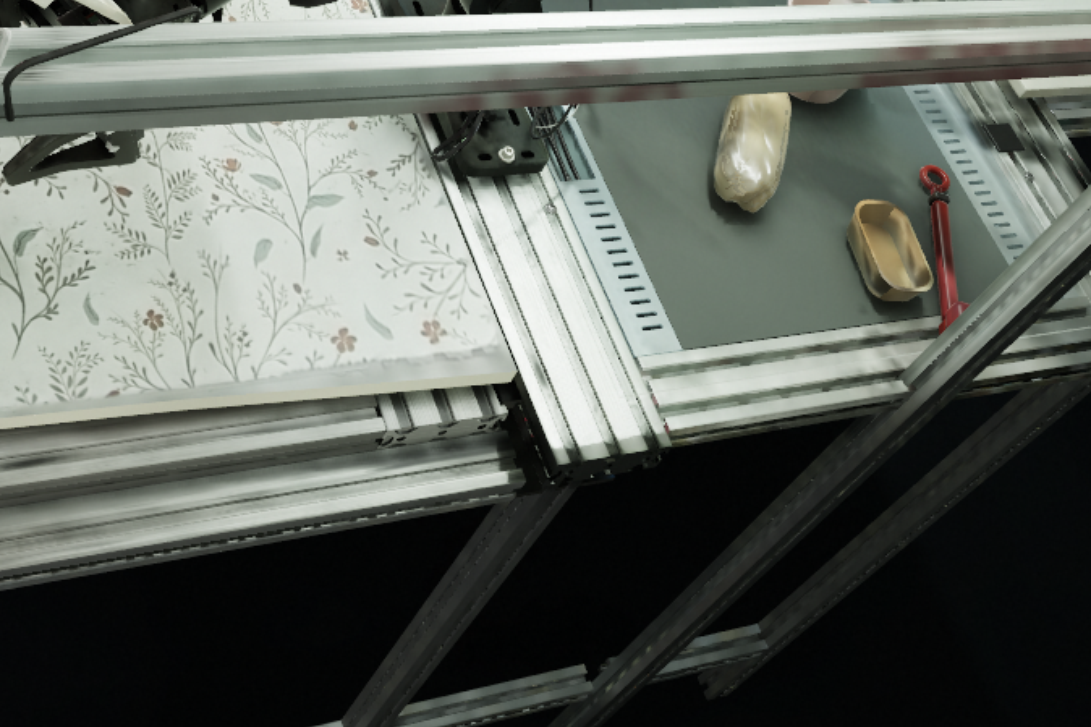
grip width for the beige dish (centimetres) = 5
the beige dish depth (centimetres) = 124
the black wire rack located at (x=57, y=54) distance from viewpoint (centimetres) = 59
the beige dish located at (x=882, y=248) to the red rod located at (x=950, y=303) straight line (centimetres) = 7
